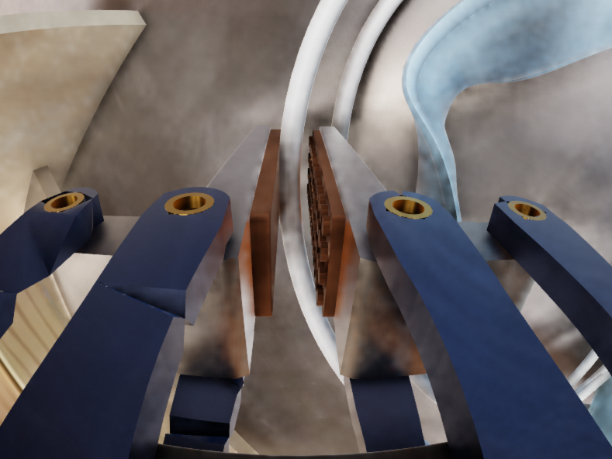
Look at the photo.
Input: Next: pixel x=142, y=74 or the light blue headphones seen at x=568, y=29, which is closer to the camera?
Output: the light blue headphones seen at x=568, y=29
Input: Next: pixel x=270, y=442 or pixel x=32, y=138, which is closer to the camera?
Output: pixel x=32, y=138
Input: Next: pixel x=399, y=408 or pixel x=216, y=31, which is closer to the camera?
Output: pixel x=399, y=408
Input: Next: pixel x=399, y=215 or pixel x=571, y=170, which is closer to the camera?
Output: pixel x=399, y=215
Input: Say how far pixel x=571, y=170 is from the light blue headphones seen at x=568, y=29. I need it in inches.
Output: 2.2 in
